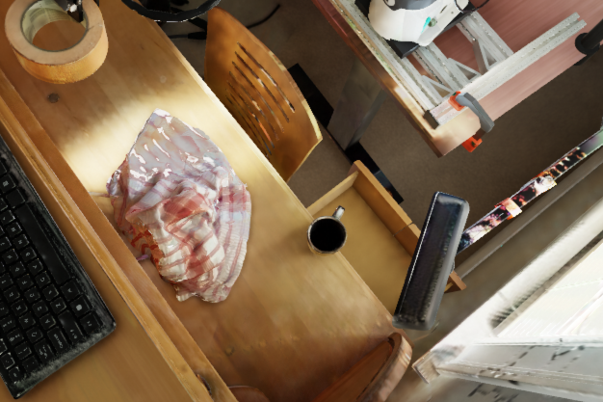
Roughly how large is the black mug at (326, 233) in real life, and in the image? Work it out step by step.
Real size: about 7.5 cm
Endpoints: (325, 216), (328, 255)
Size in the image = sqrt((328 - 325)^2 + (255 - 216)^2) = 39 px
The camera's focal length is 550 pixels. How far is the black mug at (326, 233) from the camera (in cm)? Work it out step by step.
Distance from the camera = focal length * real size / size in the image = 550 * 7.5 / 39 = 105.8 cm
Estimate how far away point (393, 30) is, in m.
1.179
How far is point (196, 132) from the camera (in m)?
1.178
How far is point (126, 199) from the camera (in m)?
1.098
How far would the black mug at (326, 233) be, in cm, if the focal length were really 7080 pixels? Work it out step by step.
Distance from the camera = focal length * real size / size in the image = 7080 * 7.5 / 39 = 1361.5 cm
